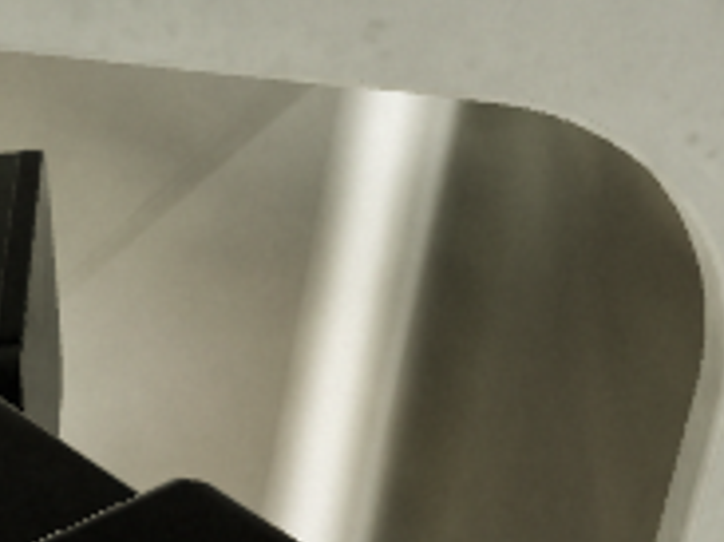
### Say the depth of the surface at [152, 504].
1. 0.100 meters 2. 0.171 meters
1.

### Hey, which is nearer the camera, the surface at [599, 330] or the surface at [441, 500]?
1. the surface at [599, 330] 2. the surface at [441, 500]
1.

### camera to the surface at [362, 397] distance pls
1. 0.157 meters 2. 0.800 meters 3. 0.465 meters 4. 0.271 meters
3.

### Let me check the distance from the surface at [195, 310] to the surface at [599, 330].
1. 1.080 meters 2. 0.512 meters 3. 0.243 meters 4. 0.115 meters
4.

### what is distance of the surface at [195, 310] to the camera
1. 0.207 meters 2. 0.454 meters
2.

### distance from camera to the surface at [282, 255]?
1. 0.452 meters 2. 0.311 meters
1.

